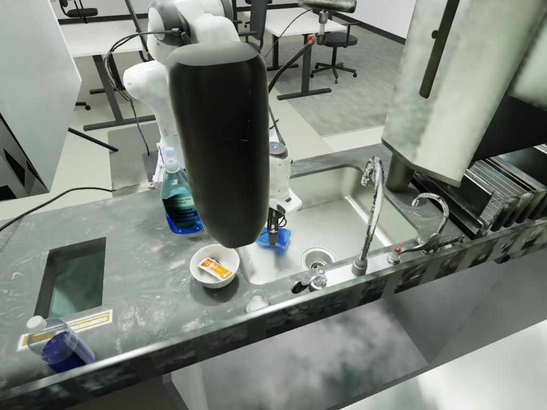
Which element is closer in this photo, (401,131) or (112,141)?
(401,131)

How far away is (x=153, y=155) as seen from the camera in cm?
139.8

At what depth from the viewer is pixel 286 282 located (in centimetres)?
77.2

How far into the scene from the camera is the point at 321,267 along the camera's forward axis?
0.805m

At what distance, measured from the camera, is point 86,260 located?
103.9 cm

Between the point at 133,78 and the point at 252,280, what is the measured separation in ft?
2.370

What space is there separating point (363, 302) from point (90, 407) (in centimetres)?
69.1

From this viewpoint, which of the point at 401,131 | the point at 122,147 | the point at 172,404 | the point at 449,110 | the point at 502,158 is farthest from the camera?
the point at 122,147

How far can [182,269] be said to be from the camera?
0.801 m

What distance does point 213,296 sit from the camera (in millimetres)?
743

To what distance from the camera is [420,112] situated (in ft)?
1.745

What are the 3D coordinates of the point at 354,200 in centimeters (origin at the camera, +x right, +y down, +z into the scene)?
(31.5, -1.5, 120.4)

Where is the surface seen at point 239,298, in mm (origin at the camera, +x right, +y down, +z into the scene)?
(-80, 222, 738)

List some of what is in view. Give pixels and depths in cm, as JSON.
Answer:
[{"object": "orange sachet", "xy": [209, 263], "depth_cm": 77.9}, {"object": "tap spout", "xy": [373, 215], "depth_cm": 63.2}, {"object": "tap handle", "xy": [432, 240], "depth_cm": 75.5}]

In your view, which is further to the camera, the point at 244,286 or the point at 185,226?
the point at 185,226

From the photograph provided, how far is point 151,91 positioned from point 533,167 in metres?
1.229

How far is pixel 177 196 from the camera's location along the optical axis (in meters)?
0.802

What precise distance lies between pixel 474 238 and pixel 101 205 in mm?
1112
